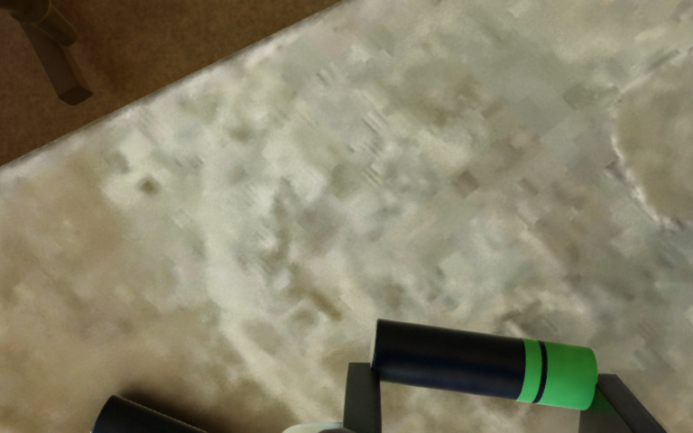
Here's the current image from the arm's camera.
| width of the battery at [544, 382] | 1.4 centimeters |
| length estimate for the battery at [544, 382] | 5.0 centimeters |
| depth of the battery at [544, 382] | 15.5 centimeters |
